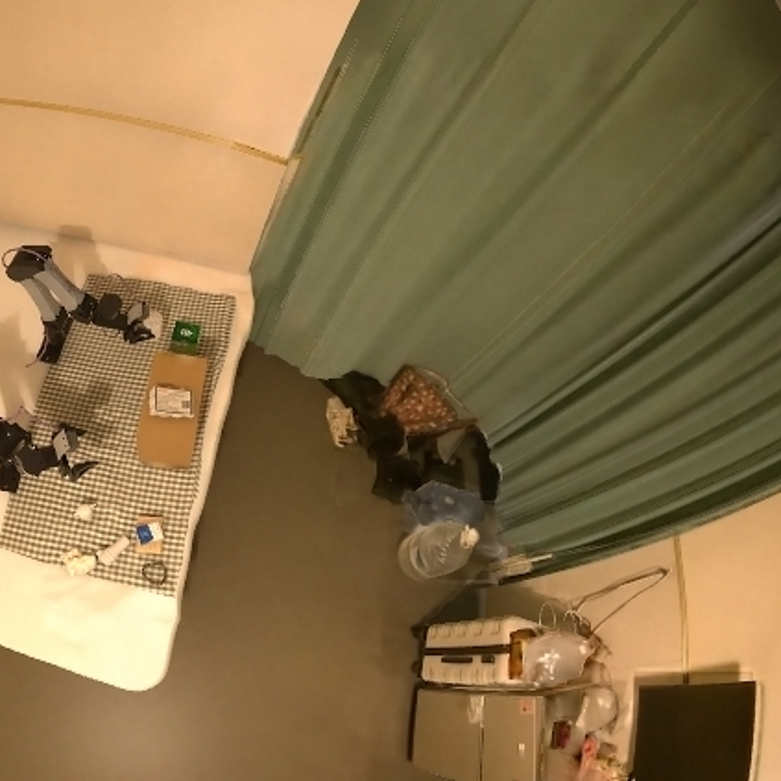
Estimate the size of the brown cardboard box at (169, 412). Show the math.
Physical size ≈ 33.9 cm
Edges: (160, 466), (179, 354)
Size in pixels = √((179 − 160)² + (466 − 354)²) = 114 px
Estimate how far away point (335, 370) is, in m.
2.35
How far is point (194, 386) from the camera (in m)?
1.23
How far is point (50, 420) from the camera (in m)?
1.26
